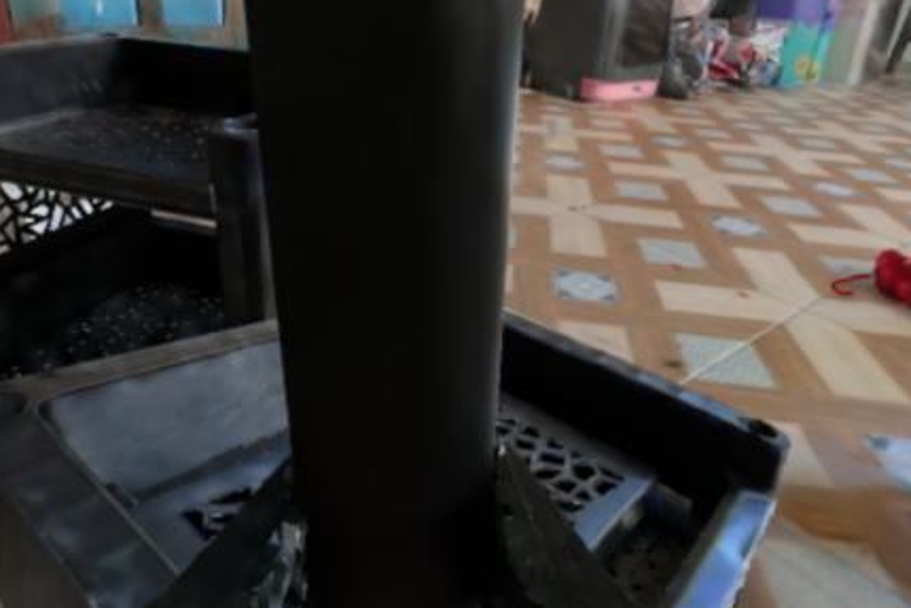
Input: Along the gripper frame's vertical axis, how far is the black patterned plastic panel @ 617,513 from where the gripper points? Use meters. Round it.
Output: You'd move 0.23 m down.
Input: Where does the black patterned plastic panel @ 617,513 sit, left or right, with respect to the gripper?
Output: Right!
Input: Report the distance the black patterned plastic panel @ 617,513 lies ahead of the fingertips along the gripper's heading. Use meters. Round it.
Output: Something like 0.19 m.
